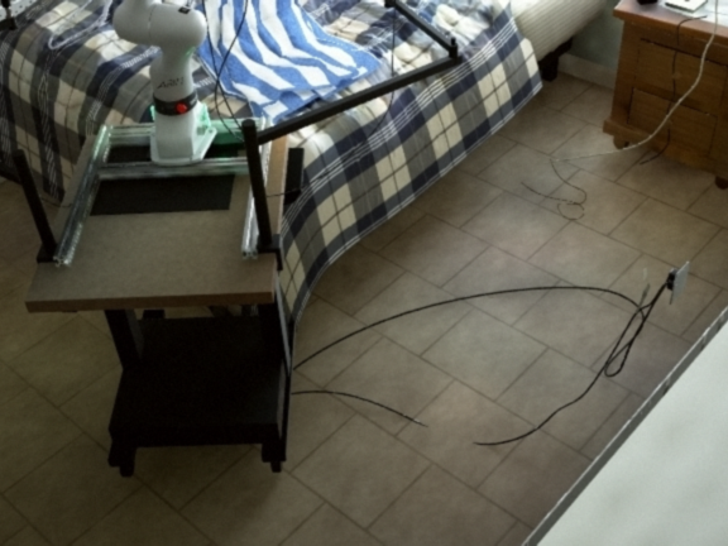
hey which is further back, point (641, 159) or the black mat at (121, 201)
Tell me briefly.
That's point (641, 159).
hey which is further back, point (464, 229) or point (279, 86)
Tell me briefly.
That's point (464, 229).
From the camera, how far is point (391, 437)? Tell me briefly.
2.85 meters, roughly.
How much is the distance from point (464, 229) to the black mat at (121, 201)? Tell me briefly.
I'd say 1.45 meters.
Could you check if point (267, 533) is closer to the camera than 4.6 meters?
Yes.
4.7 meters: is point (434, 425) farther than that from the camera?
No.
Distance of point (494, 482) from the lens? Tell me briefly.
Maybe 2.71 meters.
